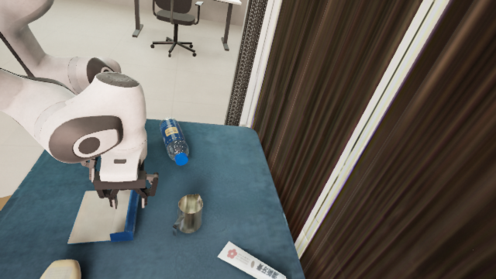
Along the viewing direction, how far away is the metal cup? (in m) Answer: 0.698 metres
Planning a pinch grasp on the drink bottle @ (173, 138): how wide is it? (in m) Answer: 0.065 metres
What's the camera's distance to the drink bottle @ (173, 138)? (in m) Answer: 0.852 metres
